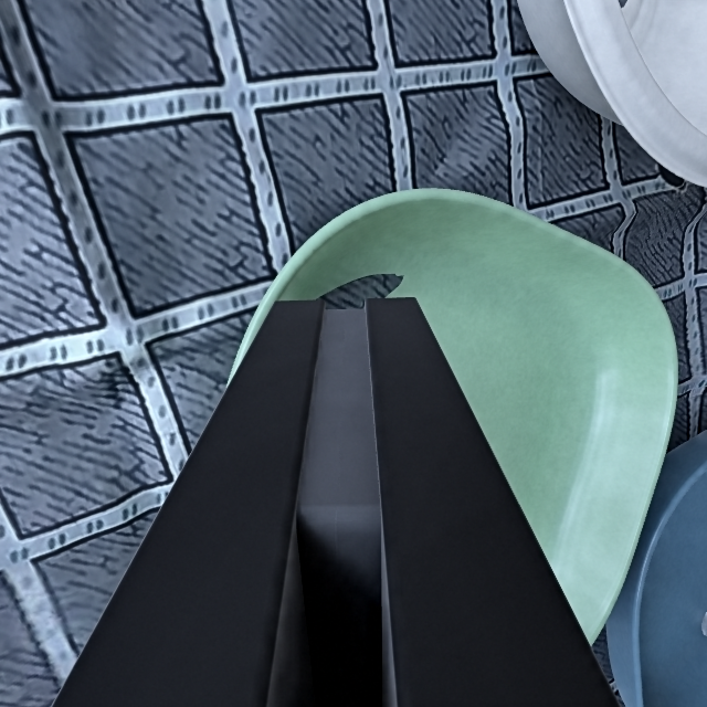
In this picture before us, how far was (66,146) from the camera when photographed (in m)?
0.094

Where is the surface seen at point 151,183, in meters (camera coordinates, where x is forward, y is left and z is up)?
(0.103, 0.043, 0.037)

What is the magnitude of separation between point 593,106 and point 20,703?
0.680ft

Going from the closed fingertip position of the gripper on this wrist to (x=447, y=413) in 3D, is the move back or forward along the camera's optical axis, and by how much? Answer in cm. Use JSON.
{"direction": "back", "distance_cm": 3.0}

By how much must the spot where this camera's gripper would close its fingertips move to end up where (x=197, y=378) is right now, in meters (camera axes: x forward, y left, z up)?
(0.047, 0.037, 0.000)

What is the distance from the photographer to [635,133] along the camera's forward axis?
4.04 inches

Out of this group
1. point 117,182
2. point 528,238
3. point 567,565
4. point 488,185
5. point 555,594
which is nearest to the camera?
point 555,594

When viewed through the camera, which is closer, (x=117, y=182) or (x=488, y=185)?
(x=117, y=182)

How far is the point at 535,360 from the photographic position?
0.521 ft

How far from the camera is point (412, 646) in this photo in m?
0.020

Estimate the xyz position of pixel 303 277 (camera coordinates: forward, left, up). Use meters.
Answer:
(0.104, 0.011, 0.017)

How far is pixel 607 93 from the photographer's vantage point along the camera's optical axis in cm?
9.7

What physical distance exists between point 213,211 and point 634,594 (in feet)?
0.605

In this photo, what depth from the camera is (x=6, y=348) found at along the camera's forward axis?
9.9cm

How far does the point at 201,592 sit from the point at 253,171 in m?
0.105

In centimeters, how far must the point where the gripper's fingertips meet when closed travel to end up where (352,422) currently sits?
2.9

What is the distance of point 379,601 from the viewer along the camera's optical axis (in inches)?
1.22

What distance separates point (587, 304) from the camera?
0.494 ft

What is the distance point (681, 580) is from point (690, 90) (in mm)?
208

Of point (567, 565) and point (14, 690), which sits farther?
point (567, 565)

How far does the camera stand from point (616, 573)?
0.525ft

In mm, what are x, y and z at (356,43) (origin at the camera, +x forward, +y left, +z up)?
(118, -1, 77)

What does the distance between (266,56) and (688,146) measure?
0.097 metres

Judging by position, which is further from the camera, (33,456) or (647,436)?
(647,436)

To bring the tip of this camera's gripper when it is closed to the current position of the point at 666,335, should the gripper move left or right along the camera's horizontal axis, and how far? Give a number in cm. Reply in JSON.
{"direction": "right", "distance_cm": 9.7}

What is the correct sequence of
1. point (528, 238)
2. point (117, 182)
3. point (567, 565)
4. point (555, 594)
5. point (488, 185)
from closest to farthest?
point (555, 594)
point (117, 182)
point (528, 238)
point (488, 185)
point (567, 565)

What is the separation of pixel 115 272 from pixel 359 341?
73mm
